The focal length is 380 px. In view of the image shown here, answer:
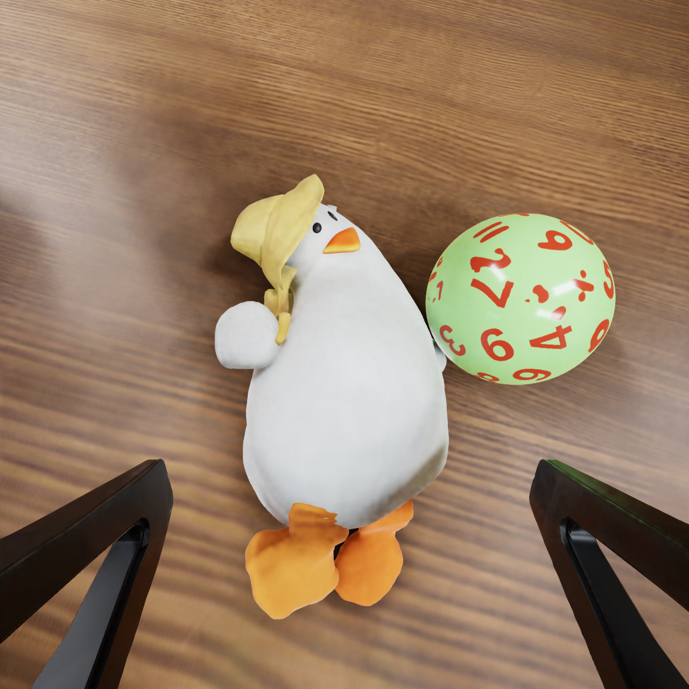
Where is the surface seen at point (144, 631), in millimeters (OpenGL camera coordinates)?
(-79, -114, -149)

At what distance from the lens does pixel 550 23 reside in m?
0.230

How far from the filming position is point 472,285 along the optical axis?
4.94 inches

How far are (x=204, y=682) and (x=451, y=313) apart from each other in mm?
169

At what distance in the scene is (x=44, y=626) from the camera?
5.87 inches

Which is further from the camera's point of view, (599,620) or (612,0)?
(612,0)

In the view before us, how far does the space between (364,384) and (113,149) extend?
21.0 cm

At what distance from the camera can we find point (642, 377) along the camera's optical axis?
0.174m

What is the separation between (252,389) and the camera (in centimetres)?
11.7

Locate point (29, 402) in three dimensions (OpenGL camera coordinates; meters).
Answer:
(-0.144, -0.027, -0.172)

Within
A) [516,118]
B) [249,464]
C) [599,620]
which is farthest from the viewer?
[516,118]

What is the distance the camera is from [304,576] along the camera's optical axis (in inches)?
4.63

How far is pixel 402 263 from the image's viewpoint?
7.45 inches

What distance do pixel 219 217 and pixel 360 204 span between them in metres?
0.074

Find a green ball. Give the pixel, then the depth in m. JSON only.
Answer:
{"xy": [484, 307], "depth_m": 0.123}

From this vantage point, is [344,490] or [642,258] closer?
[344,490]

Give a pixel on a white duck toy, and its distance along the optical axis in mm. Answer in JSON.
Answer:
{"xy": [329, 429], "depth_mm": 93}

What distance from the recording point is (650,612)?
0.150 meters

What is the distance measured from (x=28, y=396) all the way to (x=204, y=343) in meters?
0.083
